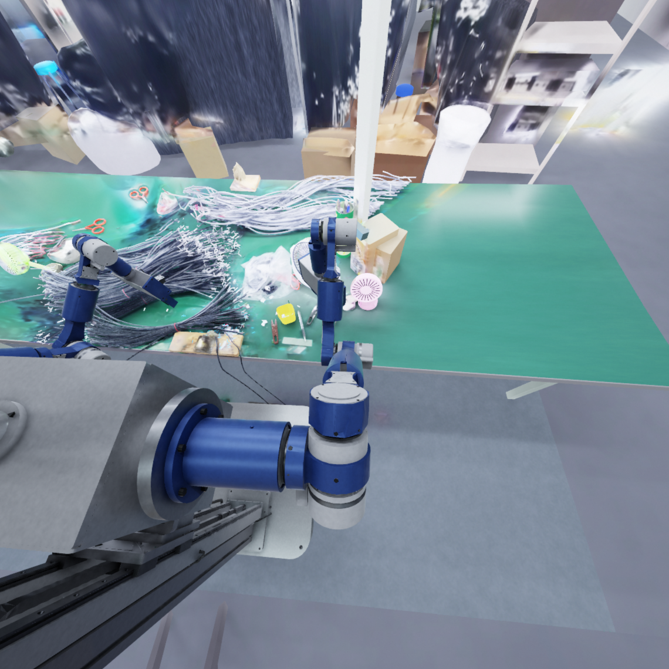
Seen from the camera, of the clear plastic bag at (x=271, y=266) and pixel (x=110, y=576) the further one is the clear plastic bag at (x=271, y=266).
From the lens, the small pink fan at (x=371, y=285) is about 33.7 inches away.
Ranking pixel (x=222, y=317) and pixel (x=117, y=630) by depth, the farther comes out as pixel (x=222, y=317).
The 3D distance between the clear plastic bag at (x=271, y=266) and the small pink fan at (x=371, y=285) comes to 15.8 inches.
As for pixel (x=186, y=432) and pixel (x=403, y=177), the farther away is pixel (x=403, y=177).
